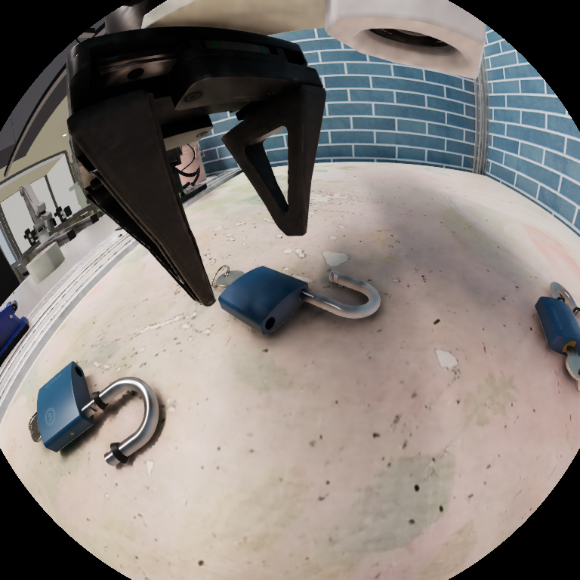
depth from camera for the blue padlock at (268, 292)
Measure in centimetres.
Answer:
That's 11.4 cm.
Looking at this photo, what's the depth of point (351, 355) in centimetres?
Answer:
9.6 cm from the camera.
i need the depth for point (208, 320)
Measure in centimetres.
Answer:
Somewhere near 12.6 cm.
